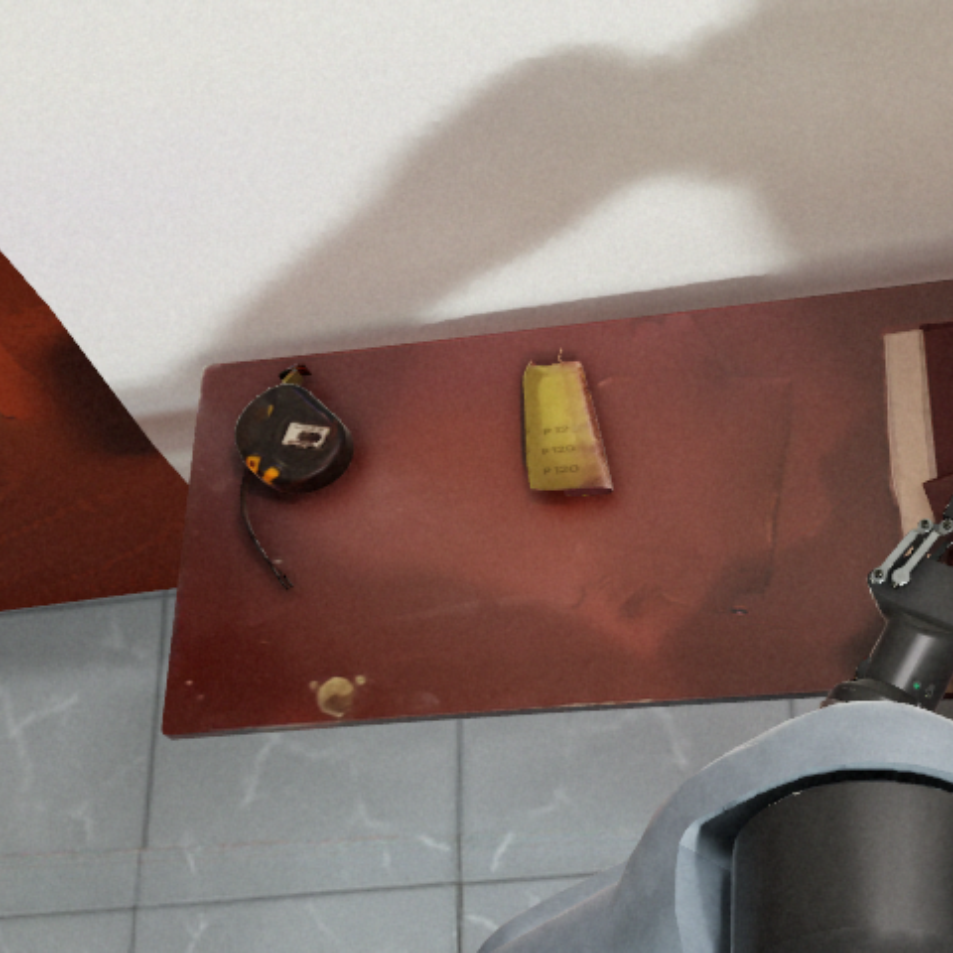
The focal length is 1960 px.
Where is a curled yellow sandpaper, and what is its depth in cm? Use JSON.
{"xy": [550, 415], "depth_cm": 138.2}
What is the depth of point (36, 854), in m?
2.119
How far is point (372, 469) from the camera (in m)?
1.425
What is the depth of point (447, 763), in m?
2.046
